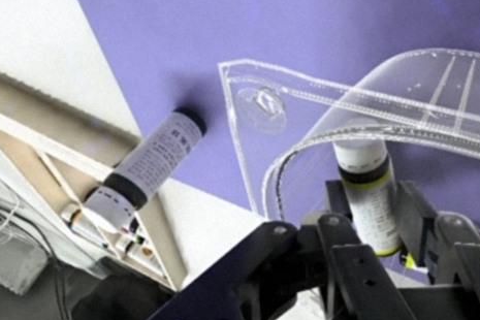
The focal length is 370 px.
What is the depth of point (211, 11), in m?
0.160
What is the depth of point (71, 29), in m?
0.219
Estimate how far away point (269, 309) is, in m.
0.118
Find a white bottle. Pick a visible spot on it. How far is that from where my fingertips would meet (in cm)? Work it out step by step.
Where the fingertips would meet: at (368, 200), depth ≈ 17.3 cm
White bottle: at (135, 183), depth ≈ 18.8 cm
Ahead = object depth - fingertip depth = 18.8 - 17.3 = 1.5 cm
Right of the fingertips ≈ -11.4 cm
Down from the fingertips ≈ -0.7 cm
Total distance = sqrt(ahead^2 + right^2 + down^2) = sqrt(1.5^2 + (-11.4)^2 + (-0.7)^2) = 11.5 cm
